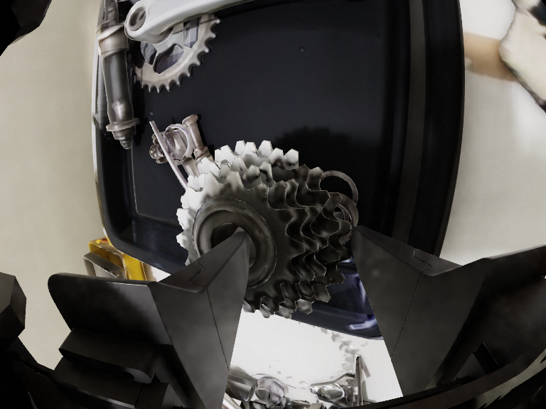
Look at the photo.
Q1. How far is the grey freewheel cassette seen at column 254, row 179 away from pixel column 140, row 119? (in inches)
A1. The distance is about 7.3 in.

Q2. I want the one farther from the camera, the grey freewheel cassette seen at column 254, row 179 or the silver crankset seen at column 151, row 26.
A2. Probably the silver crankset.

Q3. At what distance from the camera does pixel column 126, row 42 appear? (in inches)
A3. I'd estimate 7.0 in.

